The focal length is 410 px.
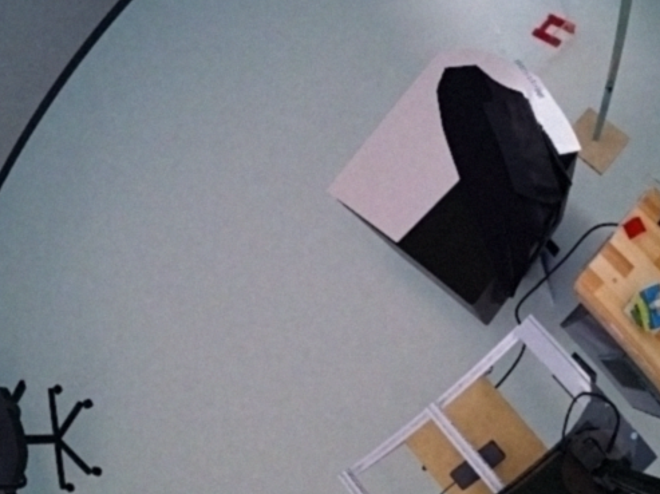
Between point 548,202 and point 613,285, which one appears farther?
point 548,202

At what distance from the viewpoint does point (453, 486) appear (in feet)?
2.981

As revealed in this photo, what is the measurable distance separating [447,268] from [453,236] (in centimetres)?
6.5

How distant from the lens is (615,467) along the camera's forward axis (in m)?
0.351

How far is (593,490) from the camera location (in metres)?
0.415

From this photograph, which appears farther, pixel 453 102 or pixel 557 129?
pixel 453 102

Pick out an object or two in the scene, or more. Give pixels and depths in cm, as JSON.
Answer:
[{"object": "bin", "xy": [400, 163], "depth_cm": 86.1}]

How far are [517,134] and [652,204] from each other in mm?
296

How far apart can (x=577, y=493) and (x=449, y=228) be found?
1.745 feet

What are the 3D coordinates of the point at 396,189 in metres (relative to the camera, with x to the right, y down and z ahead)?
(0.141, -0.121, 0.850)

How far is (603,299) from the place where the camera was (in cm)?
58.0

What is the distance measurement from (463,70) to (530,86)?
0.514 feet

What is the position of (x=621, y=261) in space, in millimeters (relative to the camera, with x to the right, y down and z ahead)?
(499, 22, 579)

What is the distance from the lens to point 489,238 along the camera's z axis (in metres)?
0.726

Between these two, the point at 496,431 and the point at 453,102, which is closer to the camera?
the point at 453,102

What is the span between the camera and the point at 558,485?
46.5 centimetres

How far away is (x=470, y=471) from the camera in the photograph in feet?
2.860

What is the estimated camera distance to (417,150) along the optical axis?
853mm
